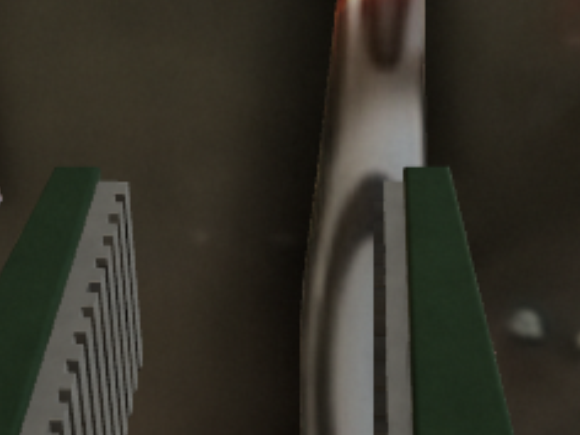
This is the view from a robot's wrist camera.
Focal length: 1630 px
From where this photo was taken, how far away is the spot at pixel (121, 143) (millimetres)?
220 millimetres.
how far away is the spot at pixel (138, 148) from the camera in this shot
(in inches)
8.7 inches.
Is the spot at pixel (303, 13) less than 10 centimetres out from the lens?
No.
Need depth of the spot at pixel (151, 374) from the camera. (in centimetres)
22.4 centimetres.
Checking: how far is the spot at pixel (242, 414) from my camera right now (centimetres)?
22.5 centimetres.
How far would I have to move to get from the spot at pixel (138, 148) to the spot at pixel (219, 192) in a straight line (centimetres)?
1.2 centimetres.
